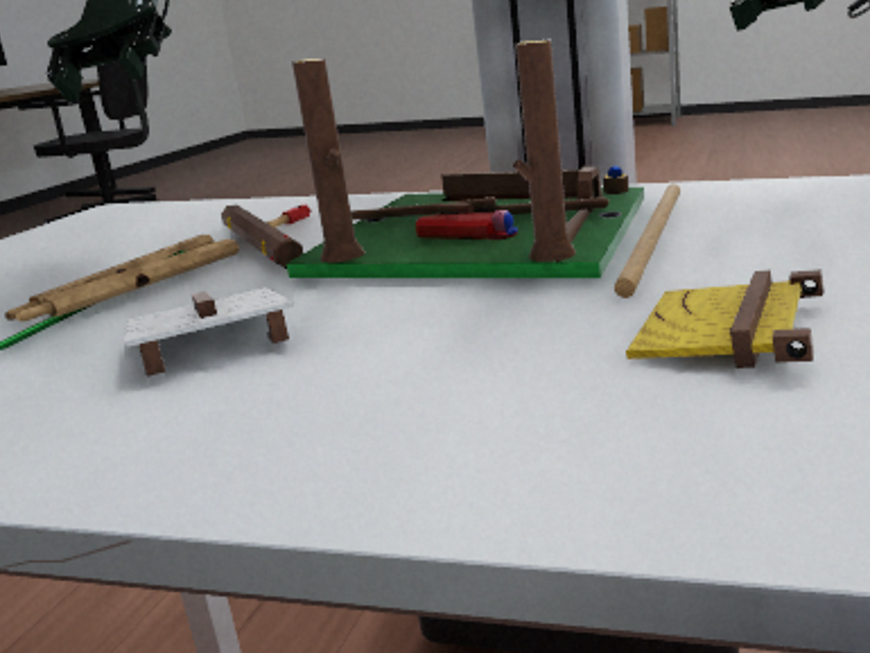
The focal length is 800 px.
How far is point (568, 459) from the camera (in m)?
0.347
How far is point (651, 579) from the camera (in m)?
0.273
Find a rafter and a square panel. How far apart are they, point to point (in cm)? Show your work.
Rafter: at (132, 283), depth: about 62.1 cm
Square panel: at (148, 328), depth: about 49.4 cm
Gap in the image plane: about 7.9 cm
Depth gap = 62.1 - 49.4 = 12.7 cm
Straight-line distance = sqrt(gap in the image plane^2 + depth gap^2) = sqrt(7.9^2 + 12.7^2) = 15.0 cm
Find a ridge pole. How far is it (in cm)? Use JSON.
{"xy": [651, 233], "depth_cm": 61.4}
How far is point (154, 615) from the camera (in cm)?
135.8
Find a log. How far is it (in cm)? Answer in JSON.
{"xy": [285, 247], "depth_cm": 65.2}
